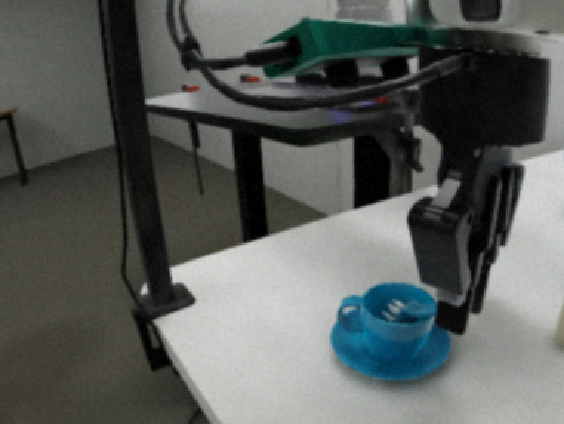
Between the spot at pixel x=549, y=358 and the spot at pixel x=64, y=306, the lens is nearest to the spot at pixel x=549, y=358.
Between the spot at pixel x=539, y=108 and the spot at pixel x=141, y=187, the nearer to the camera turns out to be the spot at pixel x=539, y=108.
Relative to the camera, the spot at pixel x=147, y=257 sits at a depth of 15.3 in.
Given the spot at pixel x=89, y=303 and the spot at pixel x=554, y=101, the farther one from the lens is the spot at pixel x=89, y=303.
